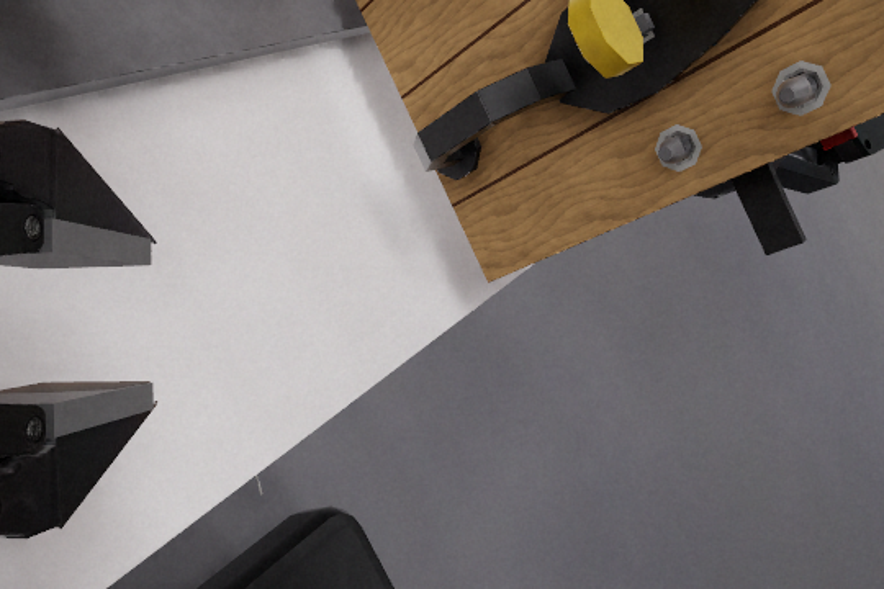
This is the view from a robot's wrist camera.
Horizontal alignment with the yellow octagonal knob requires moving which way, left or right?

right

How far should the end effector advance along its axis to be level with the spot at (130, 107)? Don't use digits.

one hundred five millimetres

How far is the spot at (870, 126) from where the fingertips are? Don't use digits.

three hundred thirty-two millimetres

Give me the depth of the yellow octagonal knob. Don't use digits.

two hundred nineteen millimetres

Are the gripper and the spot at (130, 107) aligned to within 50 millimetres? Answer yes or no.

no

